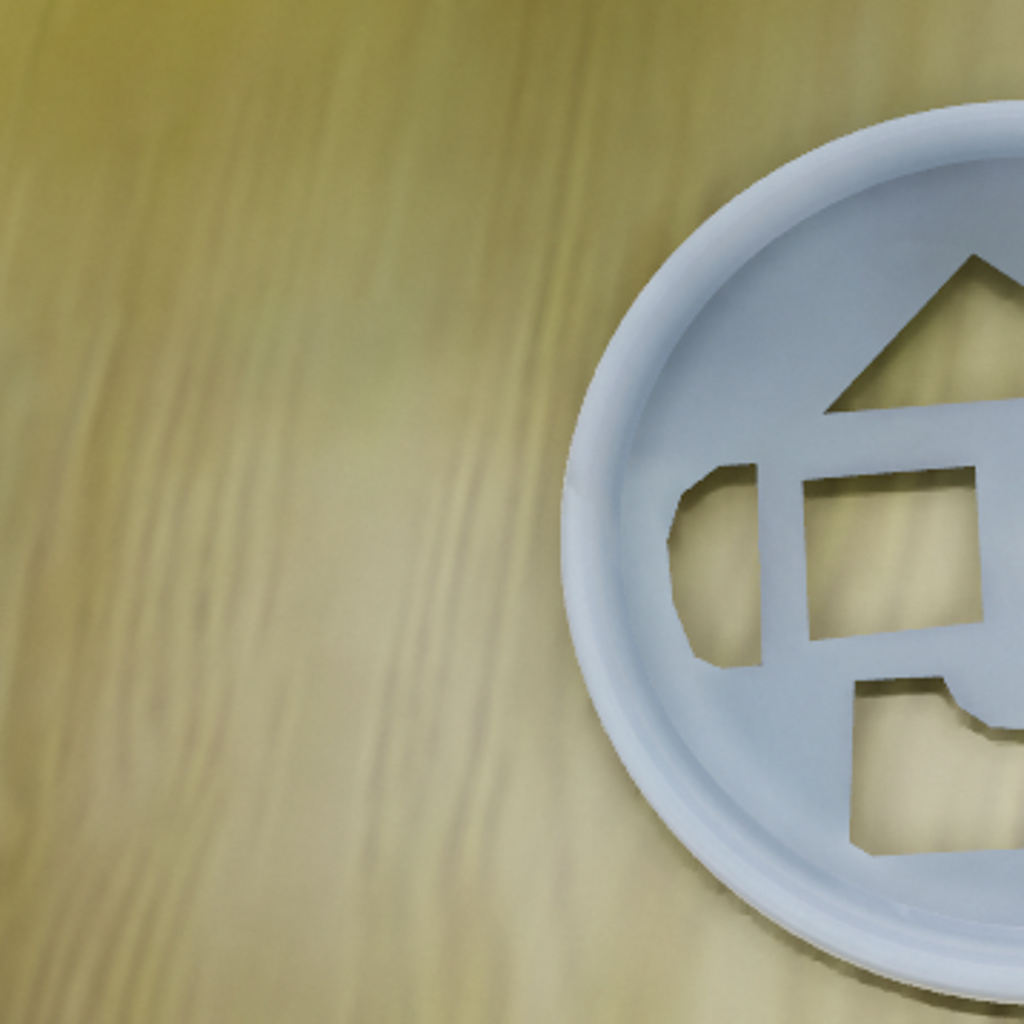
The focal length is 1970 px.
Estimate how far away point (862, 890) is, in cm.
38.6
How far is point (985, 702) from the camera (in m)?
0.394
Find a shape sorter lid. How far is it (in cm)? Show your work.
Position in the image: (828, 256)
Edges: (993, 102), (993, 1000)
Size in pixels = 1000 - 102 = 898 px
Actual size ~ 18.8 cm
Distance = focal length * actual size / size in pixels = 1970 * 18.8 / 898 = 41.2 cm
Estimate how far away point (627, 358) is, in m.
0.424
